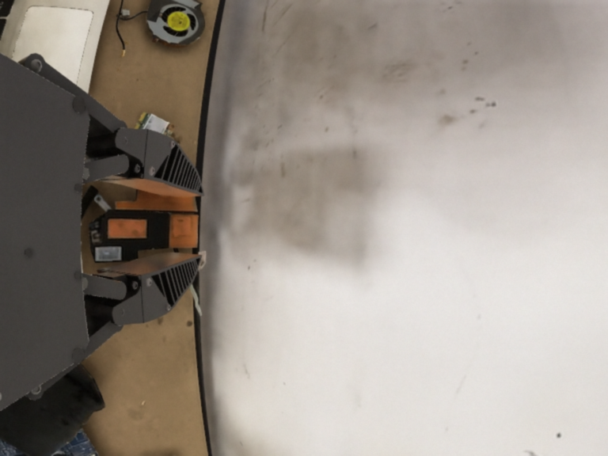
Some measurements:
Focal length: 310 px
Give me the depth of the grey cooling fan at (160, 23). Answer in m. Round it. 0.17 m
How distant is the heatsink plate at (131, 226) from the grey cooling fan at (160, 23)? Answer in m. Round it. 0.15 m
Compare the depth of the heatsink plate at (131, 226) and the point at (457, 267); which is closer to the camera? The point at (457, 267)
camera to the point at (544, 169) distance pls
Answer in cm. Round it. 8 cm
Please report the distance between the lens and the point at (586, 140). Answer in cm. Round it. 7 cm
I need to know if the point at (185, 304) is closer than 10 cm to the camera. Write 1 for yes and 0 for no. 0
